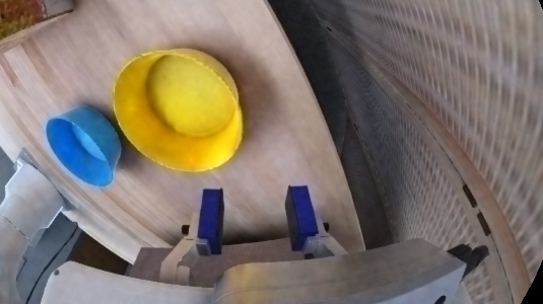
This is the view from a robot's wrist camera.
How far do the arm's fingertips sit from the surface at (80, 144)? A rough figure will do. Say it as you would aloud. twenty-nine centimetres
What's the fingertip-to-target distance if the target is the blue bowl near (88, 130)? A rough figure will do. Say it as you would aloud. twenty centimetres
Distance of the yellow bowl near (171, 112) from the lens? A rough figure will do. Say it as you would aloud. twenty-two centimetres
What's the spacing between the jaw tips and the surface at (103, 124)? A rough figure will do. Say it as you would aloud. twenty-one centimetres
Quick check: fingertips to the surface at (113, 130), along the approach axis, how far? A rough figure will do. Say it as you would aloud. twelve centimetres
